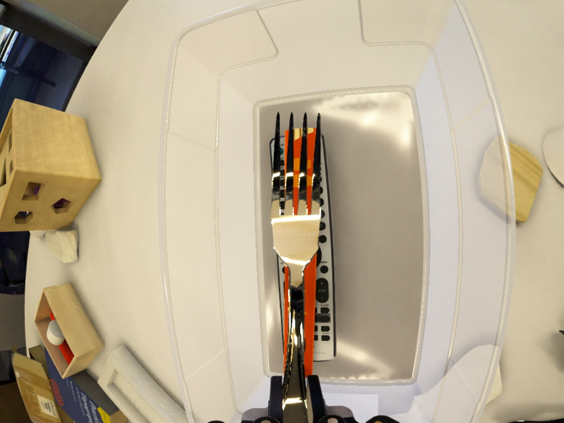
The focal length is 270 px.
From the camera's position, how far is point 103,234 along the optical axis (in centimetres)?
33.0

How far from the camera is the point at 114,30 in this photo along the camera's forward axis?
0.349 m

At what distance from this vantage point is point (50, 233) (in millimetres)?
339

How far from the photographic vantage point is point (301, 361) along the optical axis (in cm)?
12.6

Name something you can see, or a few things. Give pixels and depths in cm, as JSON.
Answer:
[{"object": "white tray", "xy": [144, 398], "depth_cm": 27.9}, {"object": "wooden shape sorter cube", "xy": [29, 153], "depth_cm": 22.4}, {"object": "metal fork", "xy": [287, 231], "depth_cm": 12.9}, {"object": "small wooden box", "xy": [71, 314], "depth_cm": 32.4}]

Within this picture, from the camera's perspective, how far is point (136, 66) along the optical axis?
0.320 meters

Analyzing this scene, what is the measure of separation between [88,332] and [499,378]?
560mm

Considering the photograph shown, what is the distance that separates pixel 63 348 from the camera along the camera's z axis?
32.9 cm

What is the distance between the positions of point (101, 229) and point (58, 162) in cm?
11.7

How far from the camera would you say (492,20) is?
18.1 cm

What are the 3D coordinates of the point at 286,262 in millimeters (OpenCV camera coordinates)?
(2, 24, 123)

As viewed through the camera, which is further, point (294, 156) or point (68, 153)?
point (68, 153)

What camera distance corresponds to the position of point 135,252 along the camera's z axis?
1.011 feet

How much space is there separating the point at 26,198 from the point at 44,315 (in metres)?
0.275

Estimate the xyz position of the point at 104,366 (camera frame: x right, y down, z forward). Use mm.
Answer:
(-274, 240, 302)

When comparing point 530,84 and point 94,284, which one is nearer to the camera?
point 530,84

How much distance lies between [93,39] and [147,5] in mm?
1362
